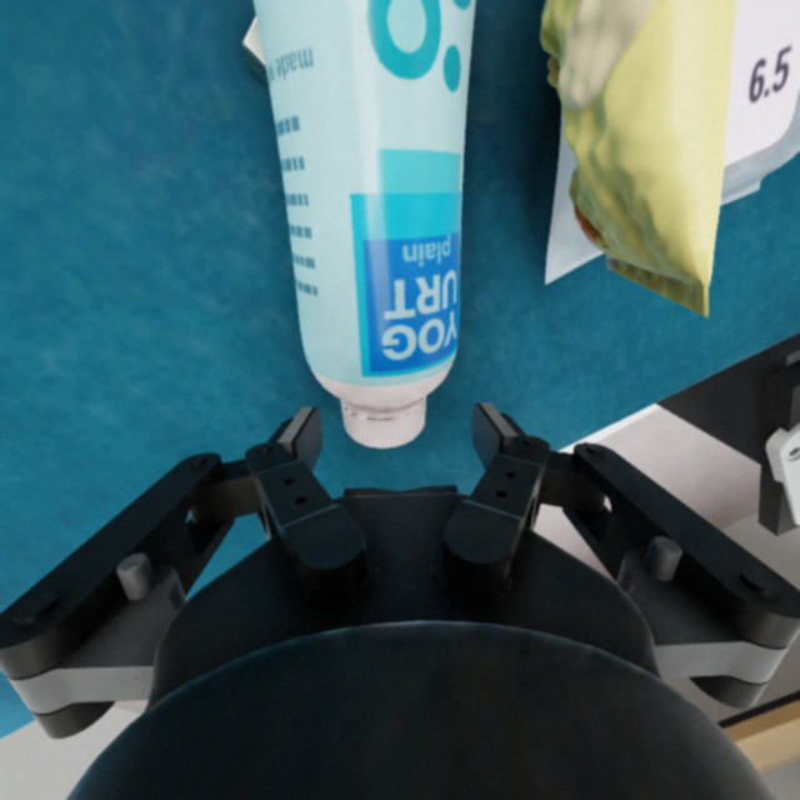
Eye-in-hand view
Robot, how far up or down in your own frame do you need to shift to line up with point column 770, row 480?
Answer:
Should be 10.4 centimetres down.
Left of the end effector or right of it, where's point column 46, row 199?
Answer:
I'd say left.
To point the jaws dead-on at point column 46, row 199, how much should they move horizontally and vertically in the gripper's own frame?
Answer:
It's 13.8 centimetres left and 9.4 centimetres up in the gripper's frame.
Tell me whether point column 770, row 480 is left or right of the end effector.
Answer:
The answer is right.
